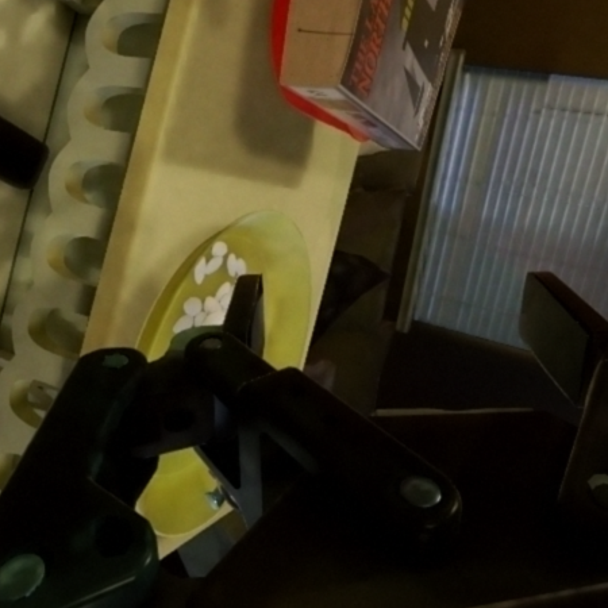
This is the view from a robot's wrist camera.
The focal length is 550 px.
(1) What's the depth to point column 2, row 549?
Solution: I'd estimate 7.3 centimetres.
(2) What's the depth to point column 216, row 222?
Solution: I'd estimate 29.8 centimetres.
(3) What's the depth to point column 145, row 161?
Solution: I'd estimate 24.2 centimetres.
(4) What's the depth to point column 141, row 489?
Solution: I'd estimate 11.5 centimetres.
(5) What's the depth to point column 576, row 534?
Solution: I'd estimate 7.2 centimetres.
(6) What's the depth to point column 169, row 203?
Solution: I'd estimate 25.6 centimetres.
